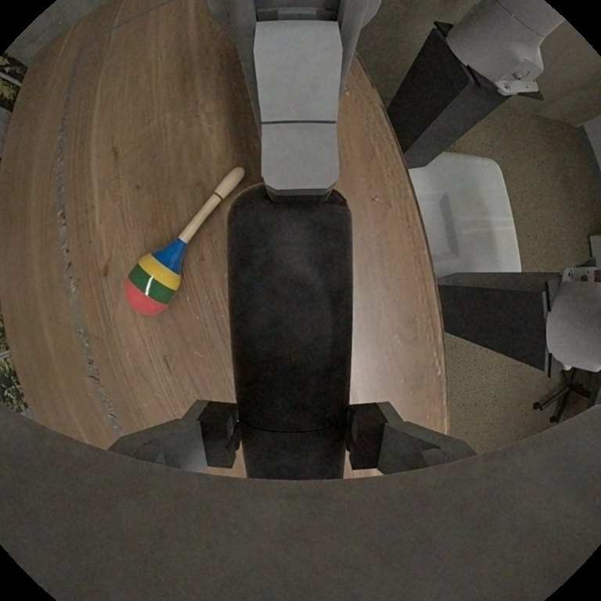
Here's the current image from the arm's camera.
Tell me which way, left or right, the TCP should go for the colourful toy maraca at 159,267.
left
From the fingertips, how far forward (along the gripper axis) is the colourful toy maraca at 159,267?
6.1 inches
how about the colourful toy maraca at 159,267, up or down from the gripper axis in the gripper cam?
up
